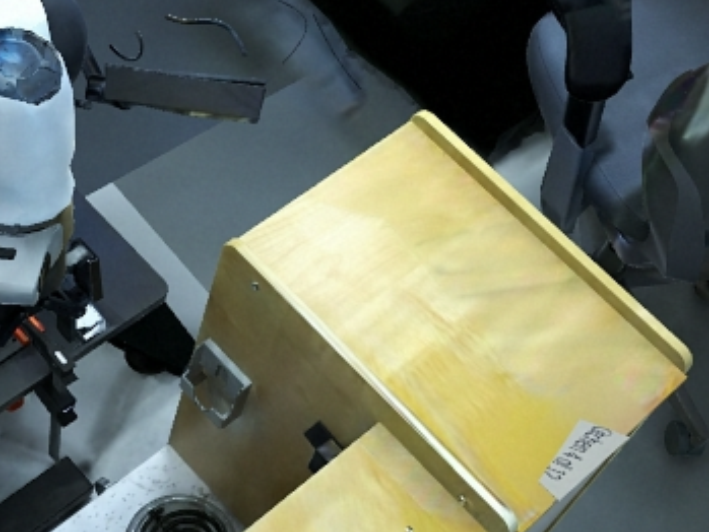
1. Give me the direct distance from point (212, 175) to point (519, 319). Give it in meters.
About 1.34m.
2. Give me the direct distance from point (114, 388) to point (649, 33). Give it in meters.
About 1.03m.
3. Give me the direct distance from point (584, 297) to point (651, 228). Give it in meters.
About 0.67m.
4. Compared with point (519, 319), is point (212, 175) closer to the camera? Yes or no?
No.
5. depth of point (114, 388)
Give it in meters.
About 2.44m.
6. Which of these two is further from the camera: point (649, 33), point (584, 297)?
Point (649, 33).
